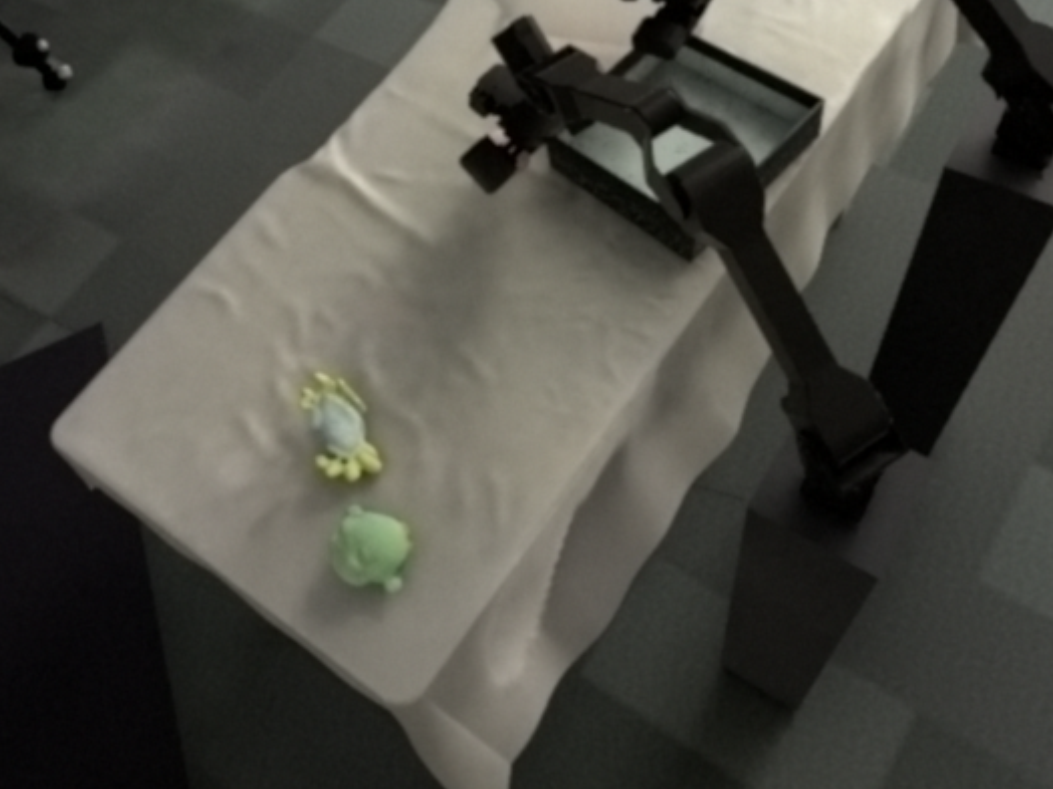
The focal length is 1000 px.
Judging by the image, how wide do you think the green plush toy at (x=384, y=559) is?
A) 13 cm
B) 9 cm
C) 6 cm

B)

